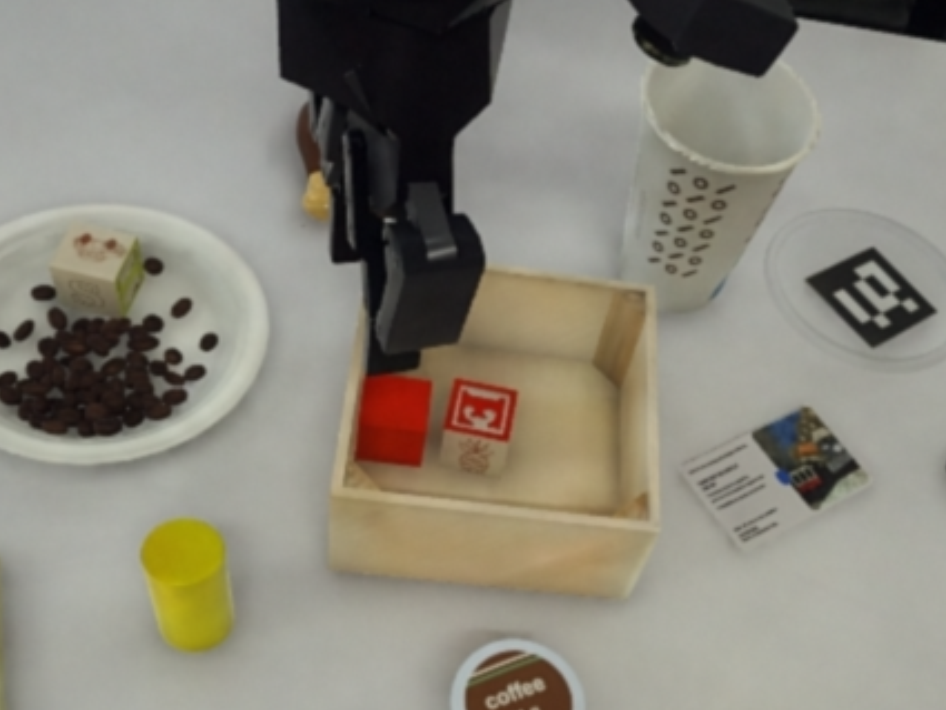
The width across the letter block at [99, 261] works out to 4.4 cm.
